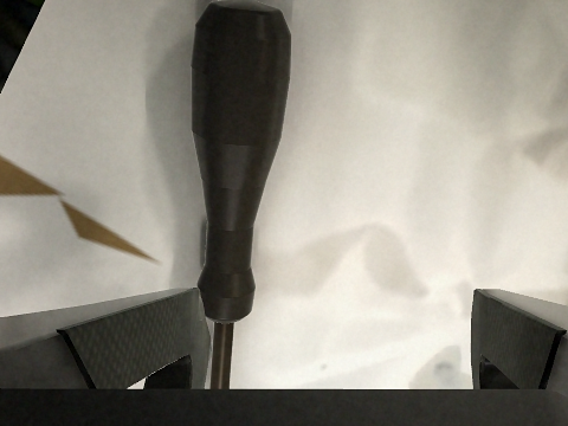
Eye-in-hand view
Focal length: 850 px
How far are the gripper fingertips from the black handled screwdriver at (247, 31)?

8.6 centimeters

Determine the axial distance between the fingertips and the spot at pixel (523, 128).

10.5 centimeters

What planar nudge makes the fingers point straight at the spot at pixel (523, 128)?

4.8 centimeters to the right, 0.7 centimeters up

the spot at pixel (163, 258) less than 6 centimeters from the end effector fingertips
Write 1 for yes and 0 for no.

0

Distance, please: fingertips to the spot at pixel (434, 232).

10.5 centimeters

